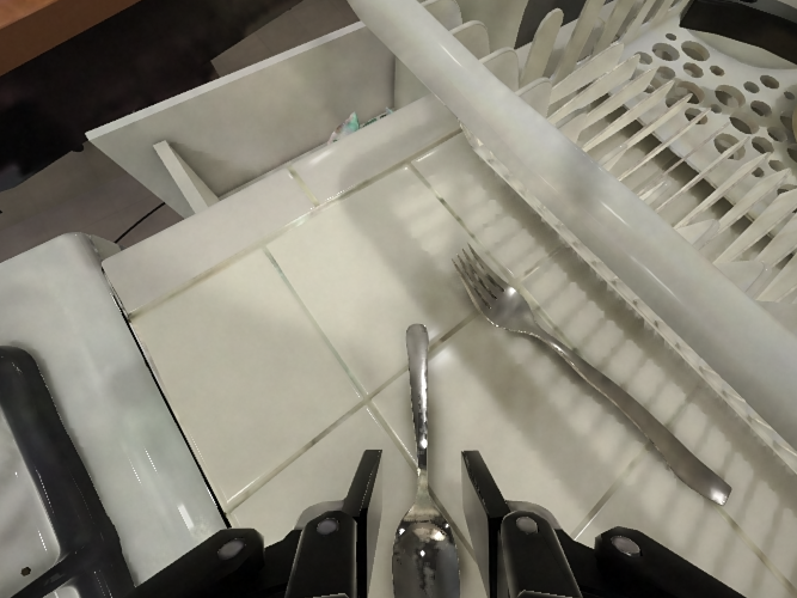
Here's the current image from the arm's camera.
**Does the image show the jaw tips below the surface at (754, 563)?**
No.

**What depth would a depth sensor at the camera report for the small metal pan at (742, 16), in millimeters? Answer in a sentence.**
Relative to the camera, the small metal pan sits at a depth of 184 mm.

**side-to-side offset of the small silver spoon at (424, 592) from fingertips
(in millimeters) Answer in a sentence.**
To be in line with the small silver spoon, the fingertips should slide 2 mm right.

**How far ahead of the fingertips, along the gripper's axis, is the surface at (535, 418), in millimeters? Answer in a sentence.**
The along-axis distance from the fingertips to the surface at (535, 418) works out to 51 mm.

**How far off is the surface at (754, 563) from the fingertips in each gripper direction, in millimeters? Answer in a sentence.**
In the end effector's own frame, reaching the surface at (754, 563) takes a move of 164 mm right, 62 mm down and 42 mm forward.

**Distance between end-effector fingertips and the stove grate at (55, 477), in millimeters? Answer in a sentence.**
The gap from the gripper tips to the stove grate is around 169 mm.

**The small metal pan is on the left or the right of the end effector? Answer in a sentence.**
The small metal pan is positioned to the gripper's right.

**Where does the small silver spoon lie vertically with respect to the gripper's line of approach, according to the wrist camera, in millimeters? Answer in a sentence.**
The TCP, moving up or down in the tool frame to center on the small silver spoon, needs to go 60 mm down.

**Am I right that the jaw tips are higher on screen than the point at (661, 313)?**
No.

